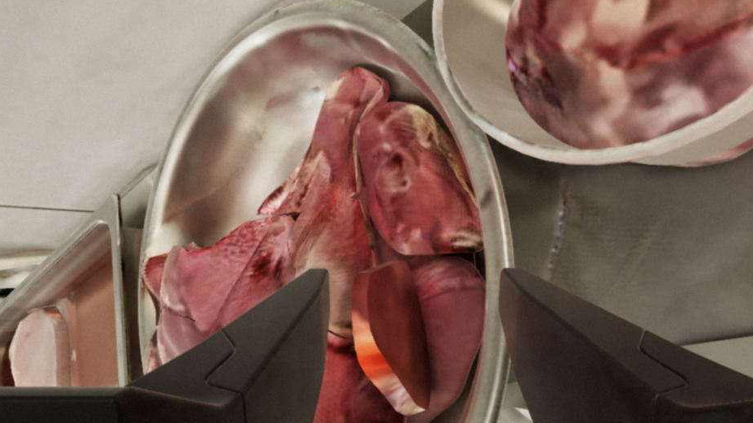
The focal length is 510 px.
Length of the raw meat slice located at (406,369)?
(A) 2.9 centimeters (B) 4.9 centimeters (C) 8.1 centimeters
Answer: C
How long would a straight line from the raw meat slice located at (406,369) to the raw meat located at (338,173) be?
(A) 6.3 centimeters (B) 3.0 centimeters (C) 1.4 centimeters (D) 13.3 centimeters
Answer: D
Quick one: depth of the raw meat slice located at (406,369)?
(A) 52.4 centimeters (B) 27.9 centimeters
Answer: B
